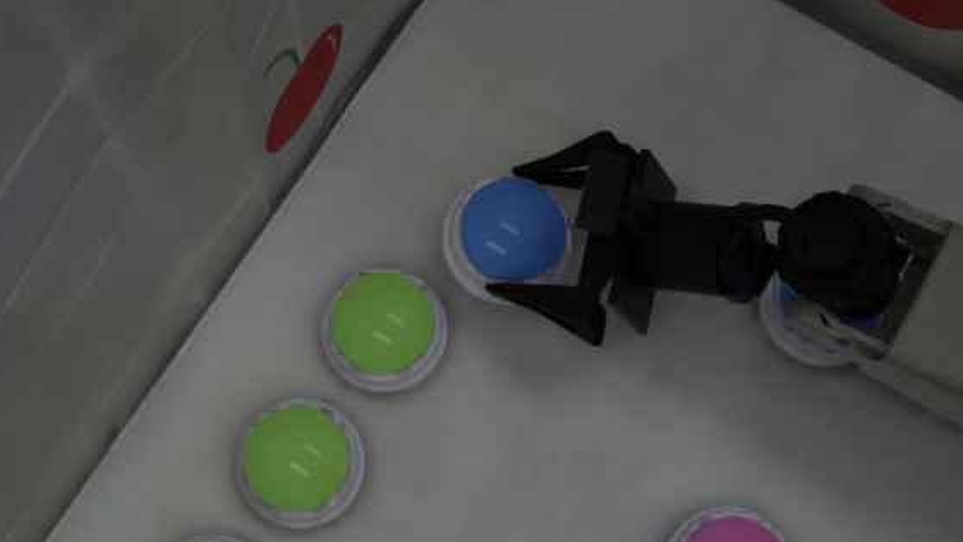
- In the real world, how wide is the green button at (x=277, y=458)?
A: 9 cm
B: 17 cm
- A: 9 cm
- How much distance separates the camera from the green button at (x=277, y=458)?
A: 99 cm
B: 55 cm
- A: 99 cm
